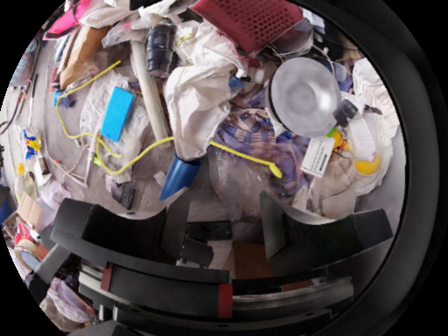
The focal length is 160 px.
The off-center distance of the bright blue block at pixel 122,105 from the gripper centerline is 265 millimetres to the left.
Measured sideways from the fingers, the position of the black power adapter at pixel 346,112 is 222 millimetres to the right.
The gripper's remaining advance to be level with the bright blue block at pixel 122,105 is 245 millimetres.
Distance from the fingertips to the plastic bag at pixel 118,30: 438 millimetres.
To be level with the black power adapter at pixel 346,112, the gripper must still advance 147 millimetres.
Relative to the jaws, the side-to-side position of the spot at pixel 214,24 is 21 millimetres to the left.
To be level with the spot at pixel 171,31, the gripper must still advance 316 millimetres.
